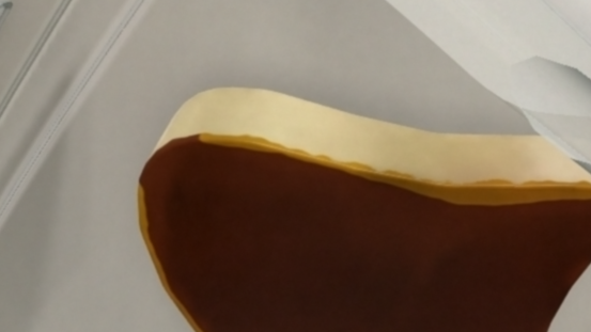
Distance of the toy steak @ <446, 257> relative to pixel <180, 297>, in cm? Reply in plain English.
A straight line from pixel <180, 297> to the toy steak @ <446, 257> would be 4.0 cm long.
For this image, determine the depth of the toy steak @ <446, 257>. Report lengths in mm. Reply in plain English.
In camera coordinates, the toy steak @ <446, 257> has a depth of 85 mm.
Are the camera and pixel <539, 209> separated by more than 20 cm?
no
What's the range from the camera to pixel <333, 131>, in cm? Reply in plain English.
Along the camera's viewing axis, pixel <333, 131> is 8.3 cm out.
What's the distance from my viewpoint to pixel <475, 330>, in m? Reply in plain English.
The camera is separated from pixel <475, 330> by 0.094 m.
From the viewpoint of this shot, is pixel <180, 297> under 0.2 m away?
yes
